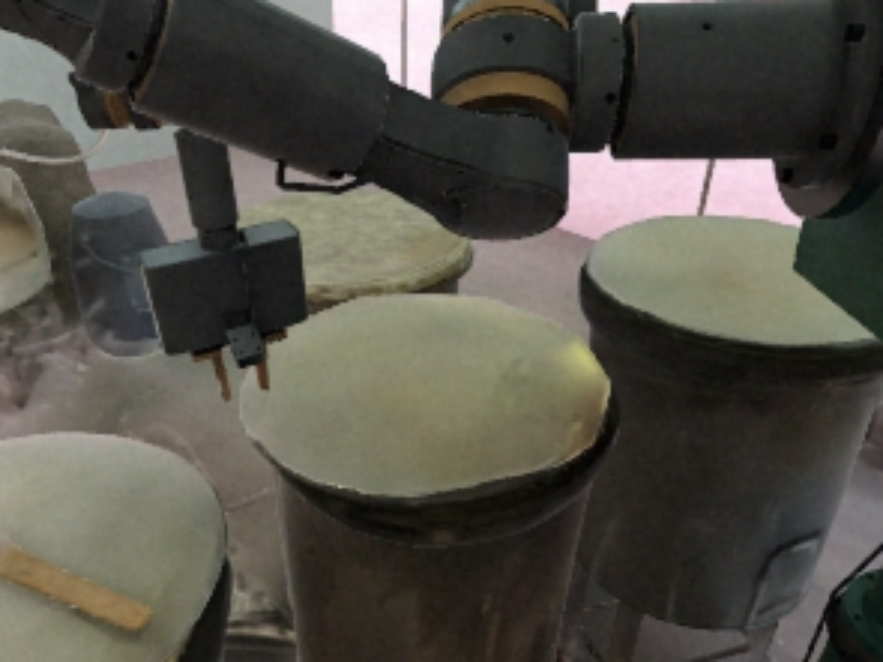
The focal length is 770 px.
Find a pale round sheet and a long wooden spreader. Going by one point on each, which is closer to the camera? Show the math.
Pale round sheet: at (372, 363), depth ~ 86.1 cm
Long wooden spreader: at (4, 564), depth ~ 60.2 cm
Compare the depths: 60.2 < 86.1
Closer to the camera: long wooden spreader
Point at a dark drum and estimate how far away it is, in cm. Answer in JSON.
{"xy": [399, 639], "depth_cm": 82.6}
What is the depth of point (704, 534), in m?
1.049
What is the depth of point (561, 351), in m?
0.872
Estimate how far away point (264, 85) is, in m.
0.376
